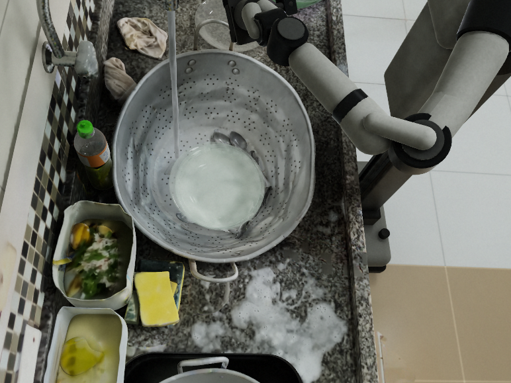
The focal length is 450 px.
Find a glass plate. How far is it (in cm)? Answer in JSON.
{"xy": [206, 200], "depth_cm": 112.0}
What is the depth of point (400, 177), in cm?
153.0
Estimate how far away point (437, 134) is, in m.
0.696
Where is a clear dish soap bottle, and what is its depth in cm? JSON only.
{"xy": [92, 149], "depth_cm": 85.9}
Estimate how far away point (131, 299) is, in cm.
89.4
